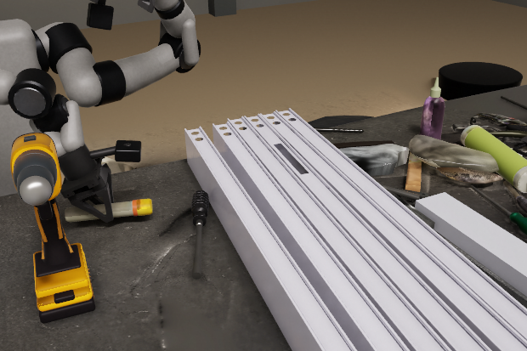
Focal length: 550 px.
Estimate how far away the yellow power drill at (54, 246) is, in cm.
76.8
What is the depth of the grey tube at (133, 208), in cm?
94.9
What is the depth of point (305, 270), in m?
0.773
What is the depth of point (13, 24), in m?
1.083
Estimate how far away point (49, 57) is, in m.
1.131
